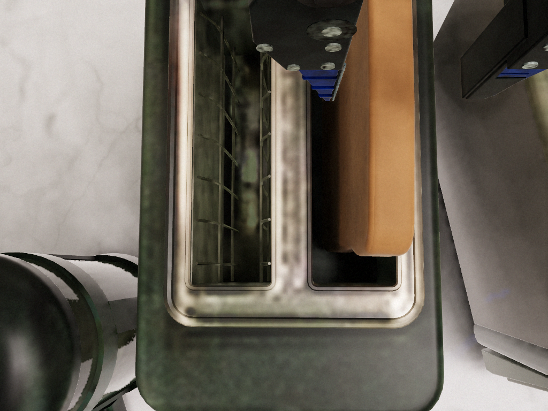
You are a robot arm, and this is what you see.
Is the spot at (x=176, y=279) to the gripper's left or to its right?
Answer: left
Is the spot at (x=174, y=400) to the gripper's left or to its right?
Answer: left
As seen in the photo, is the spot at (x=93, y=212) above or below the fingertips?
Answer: below
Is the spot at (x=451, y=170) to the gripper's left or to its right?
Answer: right
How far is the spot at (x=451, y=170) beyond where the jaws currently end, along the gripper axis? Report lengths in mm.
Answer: 192 millimetres
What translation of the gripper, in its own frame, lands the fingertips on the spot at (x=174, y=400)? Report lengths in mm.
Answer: left 81 millimetres; down 113 millimetres; forward 72 millimetres
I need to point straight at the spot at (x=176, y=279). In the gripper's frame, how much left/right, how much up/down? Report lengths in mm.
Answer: left 81 millimetres; down 63 millimetres
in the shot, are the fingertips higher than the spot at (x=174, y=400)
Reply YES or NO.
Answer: YES
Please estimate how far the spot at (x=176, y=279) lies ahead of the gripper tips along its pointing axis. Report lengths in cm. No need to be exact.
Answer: 7 centimetres
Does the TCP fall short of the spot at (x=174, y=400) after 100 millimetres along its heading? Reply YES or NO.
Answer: NO
